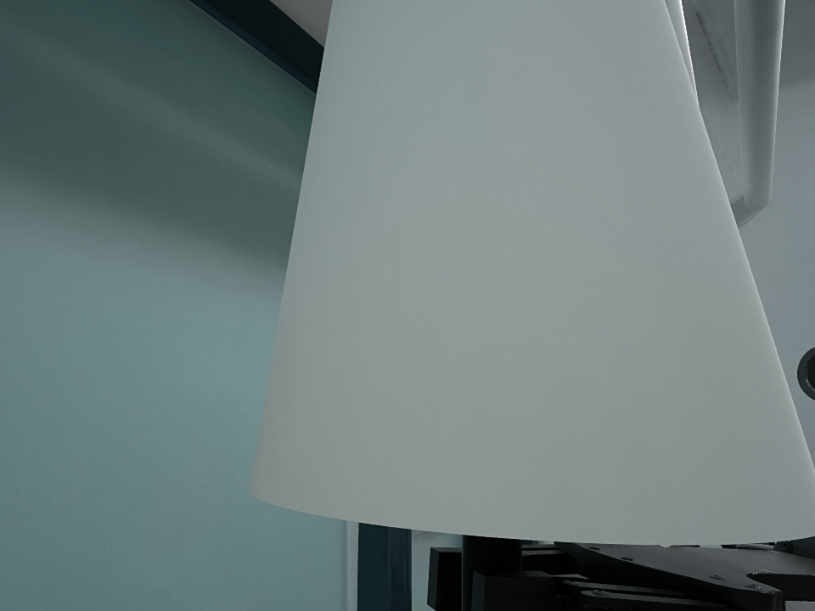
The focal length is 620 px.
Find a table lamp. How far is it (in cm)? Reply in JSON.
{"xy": [469, 278], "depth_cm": 13.5}
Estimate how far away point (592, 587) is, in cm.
16.9
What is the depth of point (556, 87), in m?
0.15
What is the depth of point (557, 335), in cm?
12.7
